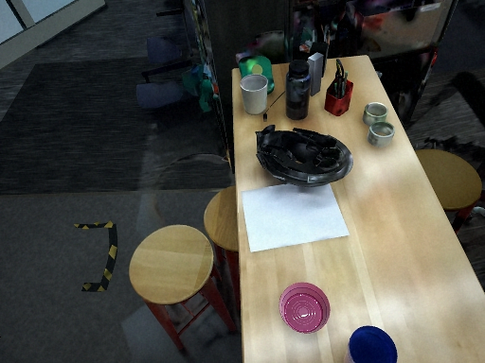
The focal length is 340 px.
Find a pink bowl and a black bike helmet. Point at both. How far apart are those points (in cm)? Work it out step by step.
Pink bowl: at (312, 313), depth ~ 83.0 cm
Black bike helmet: at (290, 143), depth ~ 107.8 cm
Difference in the image plane ~ 44.7 cm
Depth difference = 107.8 - 83.0 = 24.8 cm
Straight-line distance = sqrt(difference in the image plane**2 + depth difference**2) = sqrt(44.7**2 + 24.8**2) = 51.1 cm
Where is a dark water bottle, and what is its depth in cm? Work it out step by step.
Location: (299, 92)
Edge pixels: (298, 59), (298, 120)
Span in the image = 120 - 59 = 61 px
Actual span ~ 21.9 cm
Depth = focal length * actual span / span in the image = 340 * 21.9 / 61 = 122.1 cm
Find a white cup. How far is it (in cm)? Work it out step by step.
Location: (257, 106)
Edge pixels: (253, 73), (253, 115)
Span in the image = 115 - 73 = 42 px
Actual span ~ 15.3 cm
Depth = focal length * actual span / span in the image = 340 * 15.3 / 42 = 123.9 cm
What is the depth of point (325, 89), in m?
1.365
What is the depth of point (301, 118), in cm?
125.5
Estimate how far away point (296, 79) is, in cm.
113.1
